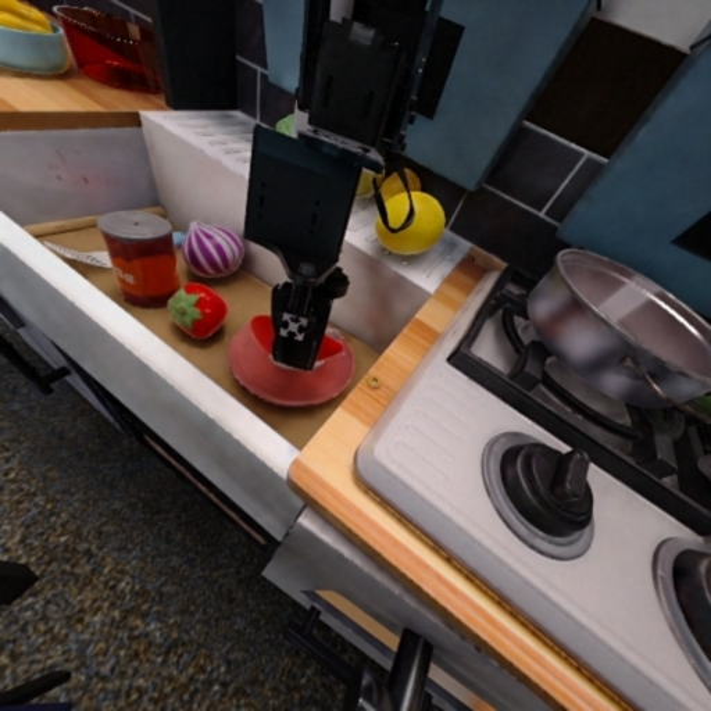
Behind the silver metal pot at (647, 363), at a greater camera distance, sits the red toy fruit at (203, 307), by 0.092 meters.
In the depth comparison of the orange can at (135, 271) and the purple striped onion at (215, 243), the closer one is the orange can.
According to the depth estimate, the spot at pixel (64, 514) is 0.474 meters from the camera.
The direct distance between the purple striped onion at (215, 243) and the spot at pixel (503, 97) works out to 0.244 meters.
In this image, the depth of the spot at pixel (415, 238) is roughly 0.205 meters.
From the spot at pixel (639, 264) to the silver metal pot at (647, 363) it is 0.139 meters.
